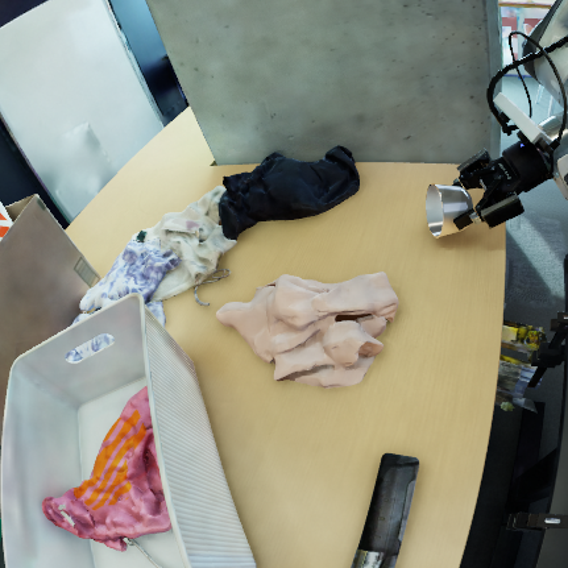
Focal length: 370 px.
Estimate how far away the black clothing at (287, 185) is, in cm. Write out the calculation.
Actual span: about 29.4 cm
Endpoints: (217, 207), (355, 165)
Span in pixels = sqrt((355 - 217)^2 + (207 - 165)^2) = 144 px
Distance = focal length * actual span / span in pixels = 370 * 29.4 / 144 = 75.5 cm
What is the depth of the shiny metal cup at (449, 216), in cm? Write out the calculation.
Actual span: about 7.6 cm
Endpoints: (449, 185), (449, 234)
Span in pixels = 234 - 185 = 49 px
Distance = focal length * actual span / span in pixels = 370 * 7.6 / 49 = 57.4 cm
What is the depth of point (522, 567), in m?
0.645
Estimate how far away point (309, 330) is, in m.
0.491
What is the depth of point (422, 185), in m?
0.732
